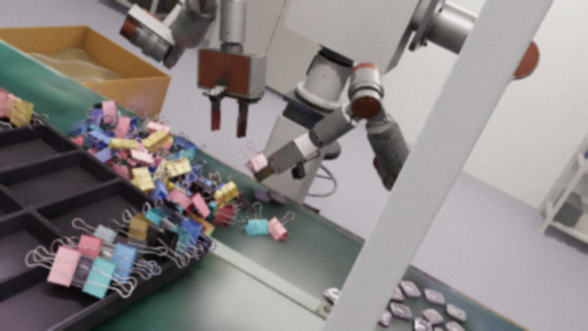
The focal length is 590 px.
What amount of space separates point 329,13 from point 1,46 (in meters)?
0.90

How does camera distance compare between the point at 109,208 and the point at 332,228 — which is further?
the point at 332,228

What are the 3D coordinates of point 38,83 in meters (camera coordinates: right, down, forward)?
(-0.651, -0.209, 1.503)

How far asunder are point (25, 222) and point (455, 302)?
919mm

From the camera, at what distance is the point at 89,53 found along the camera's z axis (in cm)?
227.1

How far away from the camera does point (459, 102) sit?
1.466ft

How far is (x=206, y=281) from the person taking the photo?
1.09 meters

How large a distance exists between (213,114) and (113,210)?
0.956ft

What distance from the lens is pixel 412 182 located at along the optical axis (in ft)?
1.57

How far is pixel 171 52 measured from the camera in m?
1.37

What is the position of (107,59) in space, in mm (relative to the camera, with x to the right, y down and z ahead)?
(-708, -403, 2237)

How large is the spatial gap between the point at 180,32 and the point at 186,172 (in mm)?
303

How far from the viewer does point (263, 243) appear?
1.26 meters

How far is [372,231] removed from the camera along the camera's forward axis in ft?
1.65

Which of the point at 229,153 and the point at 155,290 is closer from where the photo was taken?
the point at 155,290

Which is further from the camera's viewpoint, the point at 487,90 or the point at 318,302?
the point at 318,302

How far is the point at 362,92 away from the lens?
3.763ft
